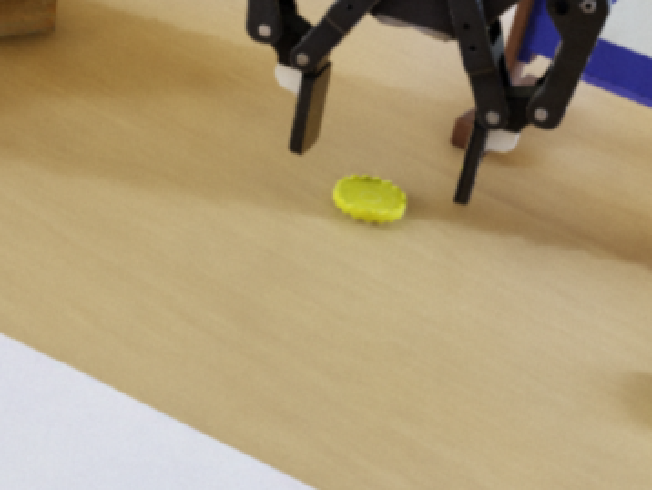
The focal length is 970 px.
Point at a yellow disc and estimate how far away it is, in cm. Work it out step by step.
Location: (383, 204)
Edge pixels: (333, 192), (405, 205)
Span in the image = sqrt((405 - 333)^2 + (205 - 192)^2) = 73 px
Real span: about 3.2 cm
Depth = focal length * real span / span in the image = 970 * 3.2 / 73 = 42.5 cm
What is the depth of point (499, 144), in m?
0.394
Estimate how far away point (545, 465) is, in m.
0.308
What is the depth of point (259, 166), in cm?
43.5
